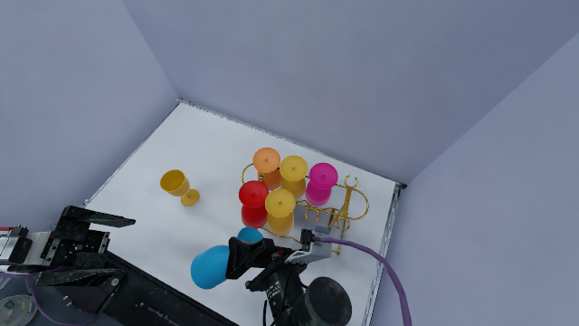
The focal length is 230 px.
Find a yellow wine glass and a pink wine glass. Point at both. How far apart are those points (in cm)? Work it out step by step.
Yellow wine glass: pixel (284, 224), depth ~ 63.3 cm
Pink wine glass: pixel (326, 180), depth ~ 60.2 cm
Offset in the image plane ~ 16.2 cm
Depth offset = 63.3 - 60.2 = 3.1 cm
Straight-line distance = sqrt(offset in the image plane**2 + depth offset**2) = sqrt(16.2**2 + 3.1**2) = 16.5 cm
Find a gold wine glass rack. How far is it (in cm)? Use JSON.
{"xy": [350, 188], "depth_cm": 59.7}
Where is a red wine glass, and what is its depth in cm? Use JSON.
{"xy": [253, 190], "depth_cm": 59.0}
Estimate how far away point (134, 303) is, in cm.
75.7
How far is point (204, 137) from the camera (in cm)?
108.0
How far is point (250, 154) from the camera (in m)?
1.036
